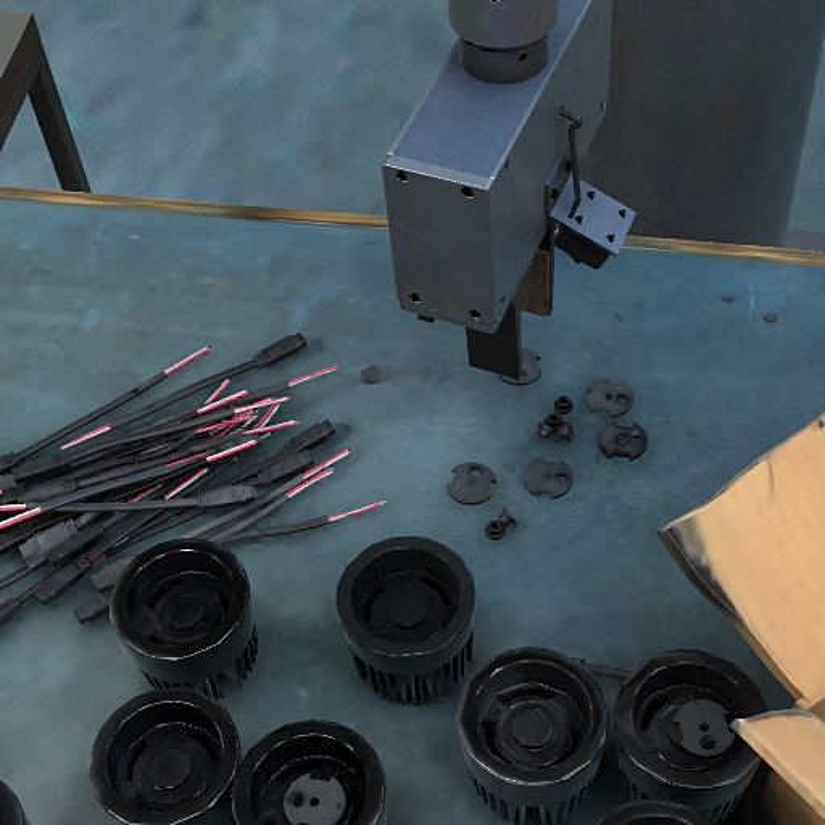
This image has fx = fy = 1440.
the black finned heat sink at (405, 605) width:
5.6 centimeters
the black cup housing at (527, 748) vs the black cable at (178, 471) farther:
The black cable
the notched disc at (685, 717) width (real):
1.9 centimeters
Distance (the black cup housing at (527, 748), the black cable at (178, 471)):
23.0 centimeters
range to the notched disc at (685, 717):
57.4 centimeters
